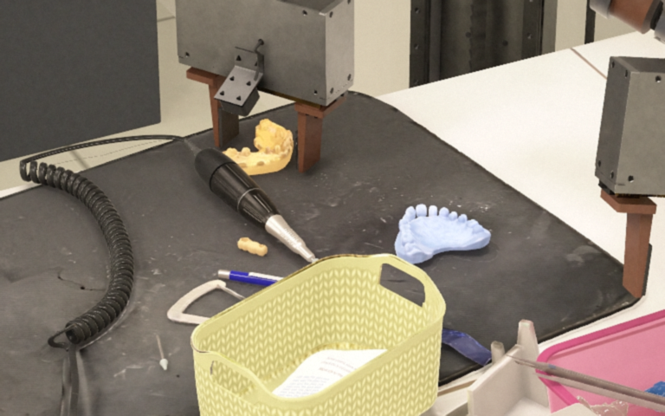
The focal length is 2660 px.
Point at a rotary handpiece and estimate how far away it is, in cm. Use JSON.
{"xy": [249, 200], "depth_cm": 210.0}
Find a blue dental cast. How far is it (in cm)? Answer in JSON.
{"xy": [445, 230], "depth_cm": 208.4}
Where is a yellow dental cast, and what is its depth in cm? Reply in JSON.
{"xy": [276, 155], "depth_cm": 217.7}
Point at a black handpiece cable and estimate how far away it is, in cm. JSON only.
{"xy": [86, 328], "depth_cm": 196.3}
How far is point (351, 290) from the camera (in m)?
1.931
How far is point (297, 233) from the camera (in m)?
2.102
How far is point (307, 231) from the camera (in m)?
2.104
